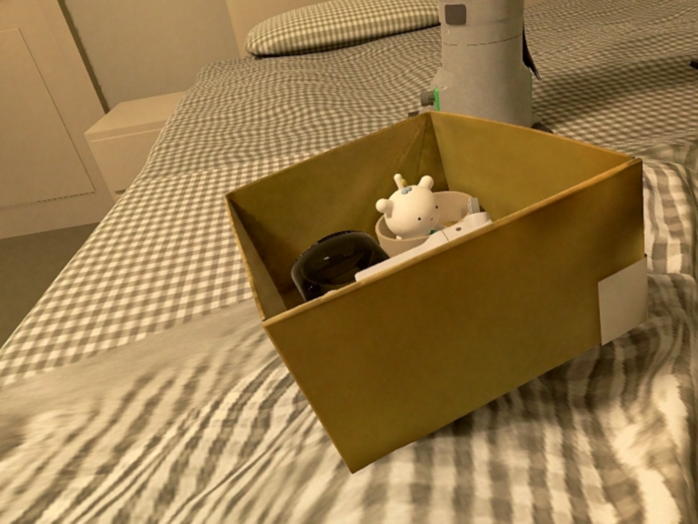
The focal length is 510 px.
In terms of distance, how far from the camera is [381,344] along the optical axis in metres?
0.23

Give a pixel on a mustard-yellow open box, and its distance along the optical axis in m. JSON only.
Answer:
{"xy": [365, 364], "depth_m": 0.237}

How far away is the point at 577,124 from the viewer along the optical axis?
77.7 centimetres

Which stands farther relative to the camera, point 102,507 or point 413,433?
point 102,507

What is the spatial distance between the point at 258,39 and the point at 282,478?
147.2 centimetres

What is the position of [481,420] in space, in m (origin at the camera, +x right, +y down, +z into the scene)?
(0.074, 0.088, 0.285)

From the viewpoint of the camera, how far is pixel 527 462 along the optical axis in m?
0.27

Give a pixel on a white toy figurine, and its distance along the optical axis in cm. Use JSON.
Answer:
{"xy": [418, 220], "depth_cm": 38.5}

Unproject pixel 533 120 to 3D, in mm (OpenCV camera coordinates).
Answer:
(283, -216, 781)

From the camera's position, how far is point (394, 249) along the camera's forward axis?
399 mm

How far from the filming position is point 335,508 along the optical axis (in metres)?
0.25

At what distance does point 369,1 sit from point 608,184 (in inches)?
60.56

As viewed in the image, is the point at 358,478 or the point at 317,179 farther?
the point at 317,179

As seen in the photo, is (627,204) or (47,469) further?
(47,469)

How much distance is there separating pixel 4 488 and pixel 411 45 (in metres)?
1.33

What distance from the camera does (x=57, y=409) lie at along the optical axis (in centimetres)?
42.2

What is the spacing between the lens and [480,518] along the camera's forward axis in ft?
0.79

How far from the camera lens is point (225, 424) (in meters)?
0.37

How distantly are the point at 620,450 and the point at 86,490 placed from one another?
1.123 feet
